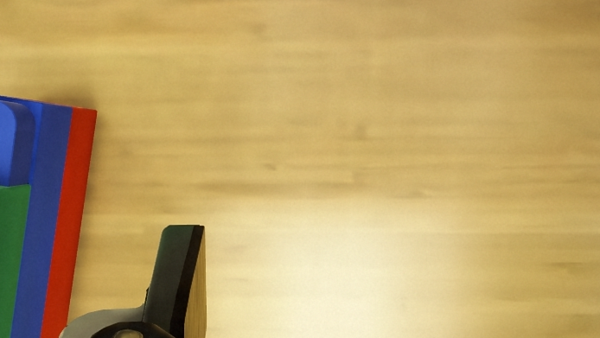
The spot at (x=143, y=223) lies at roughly 0.396m from the camera.
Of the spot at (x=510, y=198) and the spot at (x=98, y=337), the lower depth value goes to the spot at (x=98, y=337).
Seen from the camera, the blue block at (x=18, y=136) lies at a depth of 0.303m.
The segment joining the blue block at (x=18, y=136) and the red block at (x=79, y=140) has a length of 0.070m.
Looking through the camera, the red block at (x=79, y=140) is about 0.372m away.
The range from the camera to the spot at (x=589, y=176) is 0.387m.
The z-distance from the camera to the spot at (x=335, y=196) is 0.392m.
